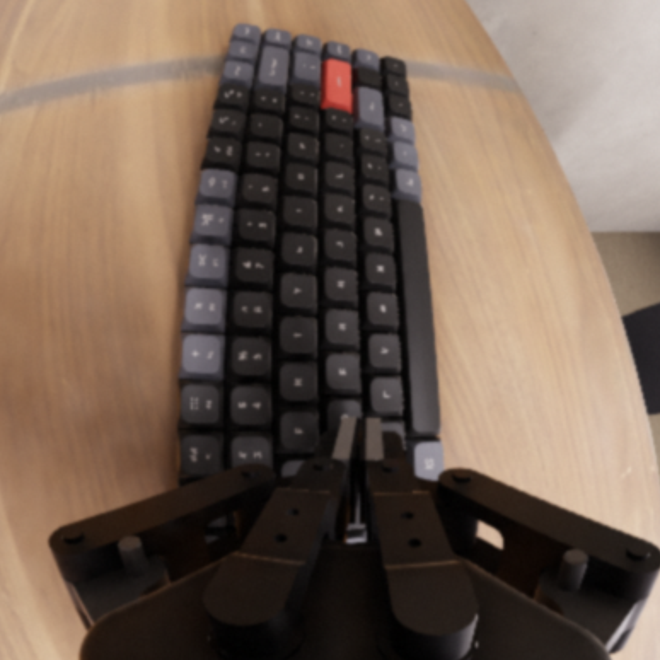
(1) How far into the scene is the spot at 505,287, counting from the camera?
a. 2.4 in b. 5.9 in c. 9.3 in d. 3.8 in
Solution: c.
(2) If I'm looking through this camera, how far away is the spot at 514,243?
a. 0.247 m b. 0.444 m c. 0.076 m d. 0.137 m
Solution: a.
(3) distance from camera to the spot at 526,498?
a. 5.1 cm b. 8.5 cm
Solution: b.
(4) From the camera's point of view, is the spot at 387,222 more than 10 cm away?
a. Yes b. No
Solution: a.
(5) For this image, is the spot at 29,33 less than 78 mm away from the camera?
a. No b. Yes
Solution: a.
